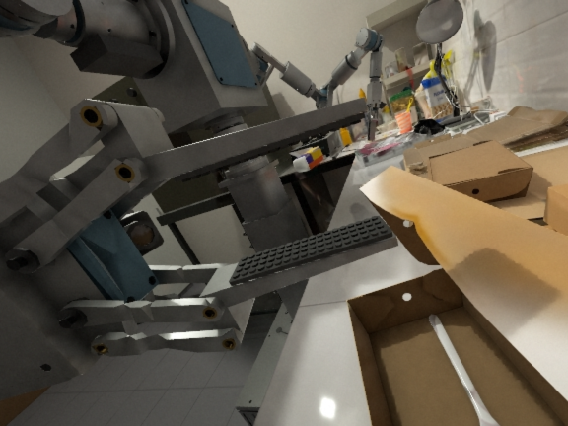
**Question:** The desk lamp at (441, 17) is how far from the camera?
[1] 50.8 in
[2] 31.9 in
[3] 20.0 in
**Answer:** 2

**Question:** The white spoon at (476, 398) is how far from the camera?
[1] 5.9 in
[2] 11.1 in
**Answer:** 1

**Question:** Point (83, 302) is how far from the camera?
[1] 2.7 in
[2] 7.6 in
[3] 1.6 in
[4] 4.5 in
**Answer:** 4

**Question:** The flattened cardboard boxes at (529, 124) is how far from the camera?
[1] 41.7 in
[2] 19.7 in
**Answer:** 2

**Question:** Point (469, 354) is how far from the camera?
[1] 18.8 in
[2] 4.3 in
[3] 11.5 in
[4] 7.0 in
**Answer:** 4

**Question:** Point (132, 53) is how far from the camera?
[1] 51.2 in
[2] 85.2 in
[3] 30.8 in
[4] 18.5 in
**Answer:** 4

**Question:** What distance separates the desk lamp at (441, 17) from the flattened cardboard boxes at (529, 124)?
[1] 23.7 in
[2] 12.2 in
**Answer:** 1

